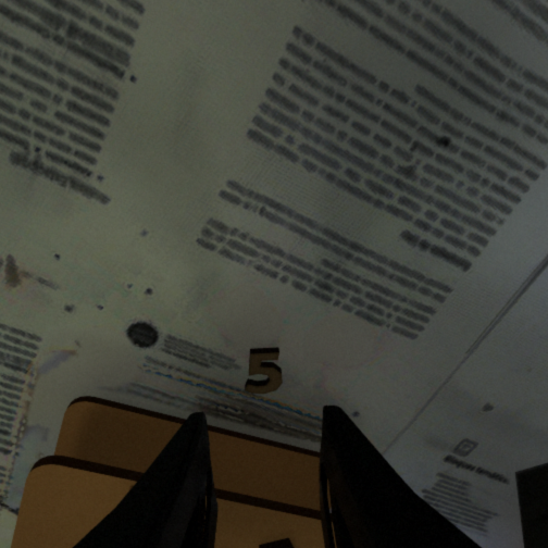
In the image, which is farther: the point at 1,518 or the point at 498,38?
the point at 1,518

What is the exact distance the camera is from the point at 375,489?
0.062 metres

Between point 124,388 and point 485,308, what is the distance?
0.114 meters

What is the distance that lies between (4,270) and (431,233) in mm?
115

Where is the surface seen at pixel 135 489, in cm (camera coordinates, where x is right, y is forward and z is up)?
(-2.2, 6.5, -3.5)

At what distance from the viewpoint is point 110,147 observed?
0.093 metres

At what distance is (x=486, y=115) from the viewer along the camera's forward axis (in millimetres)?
94

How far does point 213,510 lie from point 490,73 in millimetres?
117

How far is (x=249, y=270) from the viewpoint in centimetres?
10.9

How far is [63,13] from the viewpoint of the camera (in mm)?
81

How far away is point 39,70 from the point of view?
0.280ft

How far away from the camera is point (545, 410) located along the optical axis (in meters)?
0.138

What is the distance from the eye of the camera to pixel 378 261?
110 mm

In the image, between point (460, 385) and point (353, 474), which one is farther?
point (460, 385)

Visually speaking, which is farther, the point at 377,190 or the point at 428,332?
the point at 428,332

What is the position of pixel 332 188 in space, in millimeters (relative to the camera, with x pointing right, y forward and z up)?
(15, 100, 22)

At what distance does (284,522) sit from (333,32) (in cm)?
12.9
